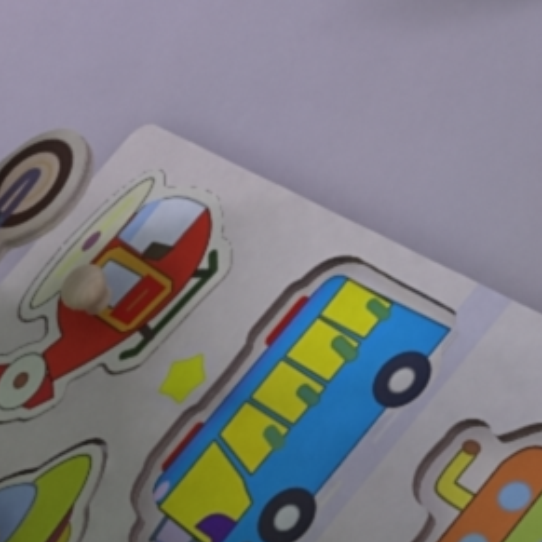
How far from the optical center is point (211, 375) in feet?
1.286

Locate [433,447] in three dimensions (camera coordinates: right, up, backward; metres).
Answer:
(0.033, -0.036, -0.343)

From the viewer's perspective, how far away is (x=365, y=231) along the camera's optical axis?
1.286 feet

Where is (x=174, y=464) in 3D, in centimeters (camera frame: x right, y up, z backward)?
(-2.2, -4.4, -38.6)

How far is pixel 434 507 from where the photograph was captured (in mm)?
338

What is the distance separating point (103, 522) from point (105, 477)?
0.49 inches

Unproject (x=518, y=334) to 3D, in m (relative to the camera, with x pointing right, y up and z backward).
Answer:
(0.051, -0.013, -0.348)

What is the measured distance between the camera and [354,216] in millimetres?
406

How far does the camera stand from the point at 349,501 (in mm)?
347

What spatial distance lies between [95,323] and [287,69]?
88 mm

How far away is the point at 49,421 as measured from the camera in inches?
16.29

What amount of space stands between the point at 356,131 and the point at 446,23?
1.44 inches

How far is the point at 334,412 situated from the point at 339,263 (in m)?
0.042

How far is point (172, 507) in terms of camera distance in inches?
14.89

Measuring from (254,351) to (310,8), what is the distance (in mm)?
117

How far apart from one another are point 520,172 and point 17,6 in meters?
0.229

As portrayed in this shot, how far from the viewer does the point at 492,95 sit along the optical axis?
0.404 metres

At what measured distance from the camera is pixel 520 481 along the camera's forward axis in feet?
1.084
